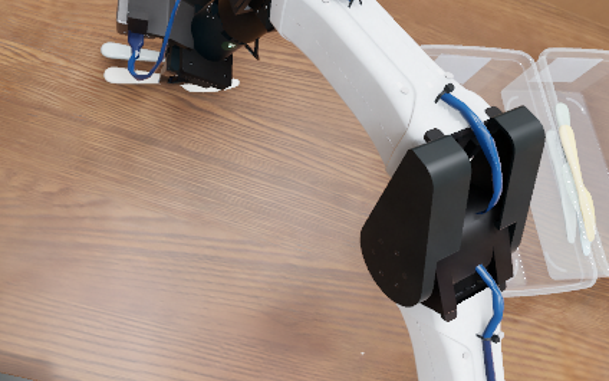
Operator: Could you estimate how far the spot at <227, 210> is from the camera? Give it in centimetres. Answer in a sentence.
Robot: The distance from the camera to the spot at <227, 210> comes out to 60.5 cm.
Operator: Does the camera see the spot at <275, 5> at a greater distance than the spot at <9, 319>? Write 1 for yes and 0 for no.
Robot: 0
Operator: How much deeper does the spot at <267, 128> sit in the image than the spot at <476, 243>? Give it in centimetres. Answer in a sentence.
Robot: The range offset of the spot at <267, 128> beyond the spot at <476, 243> is 31.4 cm.
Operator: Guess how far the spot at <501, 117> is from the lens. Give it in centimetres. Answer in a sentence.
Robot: The distance from the camera to the spot at <501, 117> comes out to 31.4 cm.
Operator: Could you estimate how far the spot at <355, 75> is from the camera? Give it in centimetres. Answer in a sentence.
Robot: The distance between the lens and the spot at <355, 75> is 34.4 cm.
